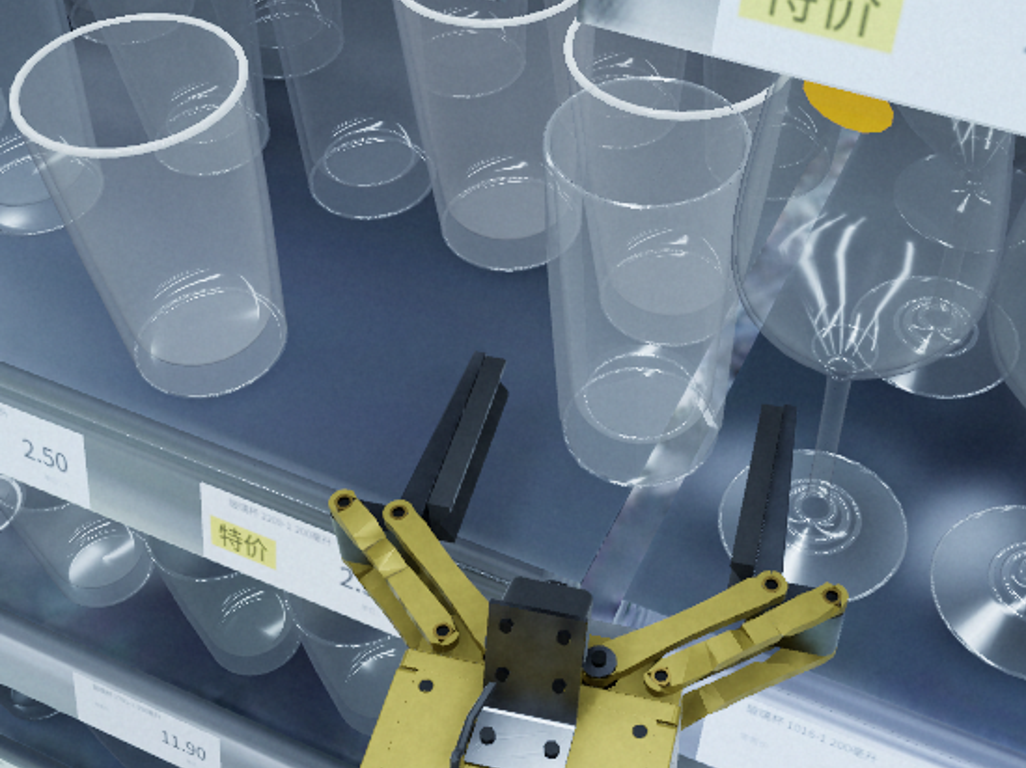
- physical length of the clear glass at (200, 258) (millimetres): 145
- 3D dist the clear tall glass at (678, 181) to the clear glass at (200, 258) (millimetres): 170
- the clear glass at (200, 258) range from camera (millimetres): 484
